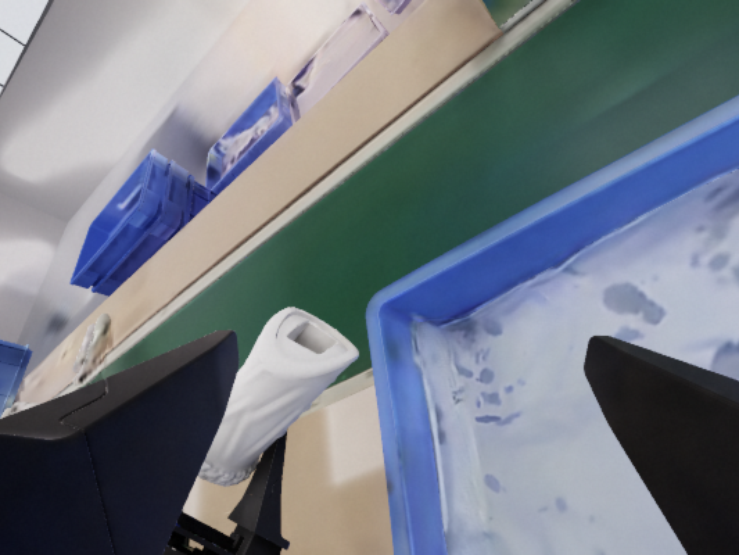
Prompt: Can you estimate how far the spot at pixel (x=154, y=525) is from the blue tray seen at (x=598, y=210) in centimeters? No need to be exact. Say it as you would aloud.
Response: Thirty-nine centimetres.

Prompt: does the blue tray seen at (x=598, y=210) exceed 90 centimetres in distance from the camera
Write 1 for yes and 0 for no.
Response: 0

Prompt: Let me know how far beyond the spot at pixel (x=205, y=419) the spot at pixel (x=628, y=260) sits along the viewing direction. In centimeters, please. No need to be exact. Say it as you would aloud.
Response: Thirty-one centimetres.

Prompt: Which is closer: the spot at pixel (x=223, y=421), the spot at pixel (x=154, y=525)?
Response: The spot at pixel (x=154, y=525).

